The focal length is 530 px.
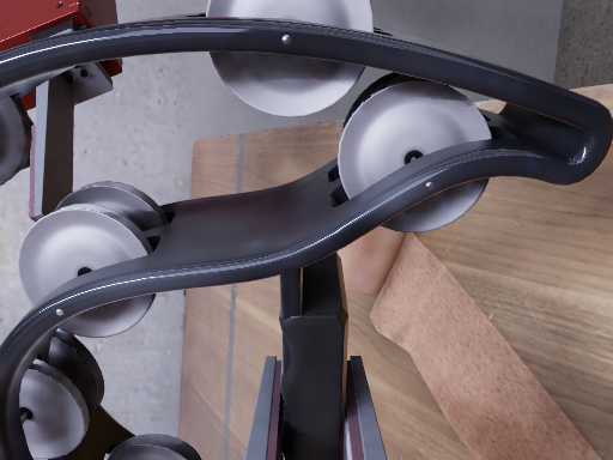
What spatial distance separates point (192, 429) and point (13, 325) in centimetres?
31.8

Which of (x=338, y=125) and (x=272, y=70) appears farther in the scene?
(x=338, y=125)

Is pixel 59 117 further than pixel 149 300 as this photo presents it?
Yes

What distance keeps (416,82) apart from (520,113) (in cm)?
3.6

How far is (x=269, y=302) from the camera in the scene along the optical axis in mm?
614

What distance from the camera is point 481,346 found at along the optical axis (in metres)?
0.337

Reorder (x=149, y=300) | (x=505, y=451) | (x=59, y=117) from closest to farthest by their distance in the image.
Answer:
(x=149, y=300), (x=59, y=117), (x=505, y=451)

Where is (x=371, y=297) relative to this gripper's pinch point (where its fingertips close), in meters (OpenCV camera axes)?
(0.052, 0.007, 0.271)

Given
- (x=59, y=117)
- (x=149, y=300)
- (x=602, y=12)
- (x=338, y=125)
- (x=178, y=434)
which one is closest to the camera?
(x=149, y=300)

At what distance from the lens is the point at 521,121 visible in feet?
0.442

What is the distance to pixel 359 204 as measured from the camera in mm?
114

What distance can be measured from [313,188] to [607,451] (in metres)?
0.230

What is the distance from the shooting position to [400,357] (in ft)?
1.341

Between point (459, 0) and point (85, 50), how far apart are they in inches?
45.93

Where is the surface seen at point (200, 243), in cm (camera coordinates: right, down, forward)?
(-2.6, 0.3, 12.8)

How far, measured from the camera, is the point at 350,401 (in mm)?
148

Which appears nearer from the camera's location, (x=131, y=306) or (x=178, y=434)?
(x=131, y=306)

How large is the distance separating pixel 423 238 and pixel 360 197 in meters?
0.282

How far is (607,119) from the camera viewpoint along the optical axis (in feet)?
0.338

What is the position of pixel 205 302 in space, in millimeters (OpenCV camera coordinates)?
(-156, 111, 816)

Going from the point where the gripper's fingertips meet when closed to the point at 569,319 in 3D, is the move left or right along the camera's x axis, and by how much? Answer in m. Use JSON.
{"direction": "right", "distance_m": 0.140}

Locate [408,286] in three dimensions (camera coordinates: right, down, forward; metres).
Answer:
(0.076, 0.042, 0.396)

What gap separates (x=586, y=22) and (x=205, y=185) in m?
0.965

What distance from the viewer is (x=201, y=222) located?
14.1cm

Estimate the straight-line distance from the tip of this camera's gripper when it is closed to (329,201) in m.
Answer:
0.072

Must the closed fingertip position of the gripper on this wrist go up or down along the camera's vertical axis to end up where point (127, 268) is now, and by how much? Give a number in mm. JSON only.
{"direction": "up", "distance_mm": 41}

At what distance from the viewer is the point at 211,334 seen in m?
0.789
